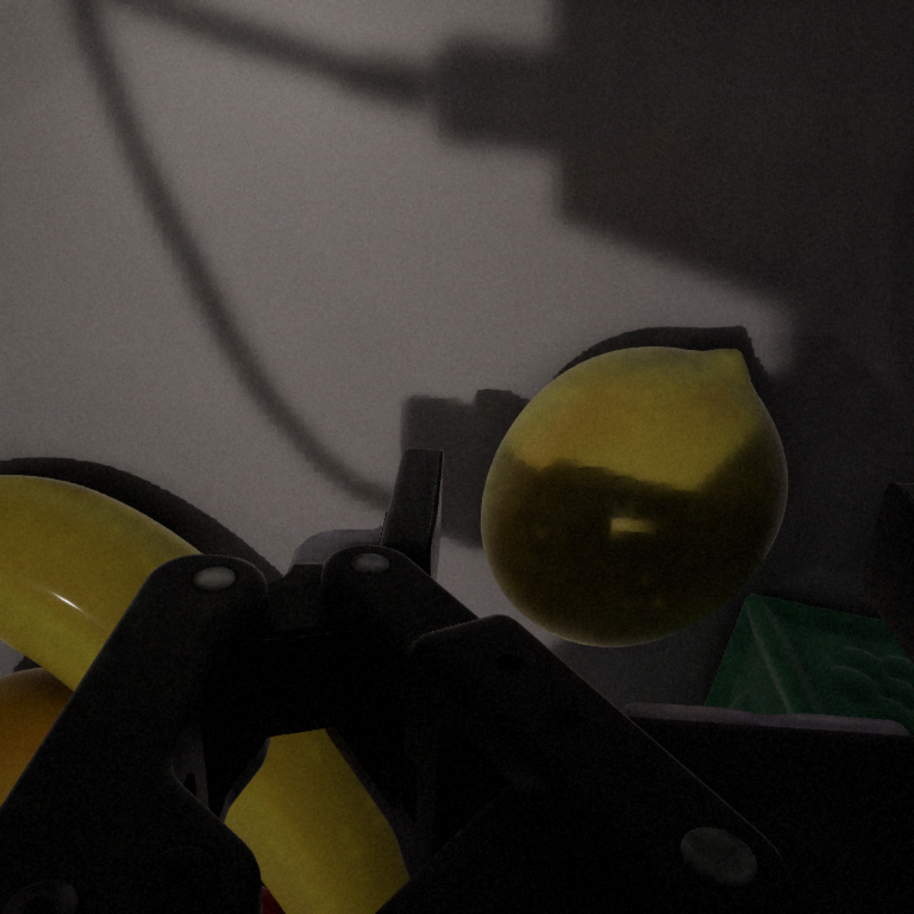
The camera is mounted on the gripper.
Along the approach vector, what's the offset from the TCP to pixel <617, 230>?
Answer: About 1.3 inches, forward only.
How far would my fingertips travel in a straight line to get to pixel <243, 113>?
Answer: My estimate: 4.2 inches.
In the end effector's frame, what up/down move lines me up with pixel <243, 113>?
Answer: The up/down offset of pixel <243, 113> from the tool axis, in the tool frame, is 2.5 inches up.
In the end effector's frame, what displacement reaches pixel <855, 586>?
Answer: Approximately 2.2 inches to the right, 1.6 inches down and 1.3 inches forward.
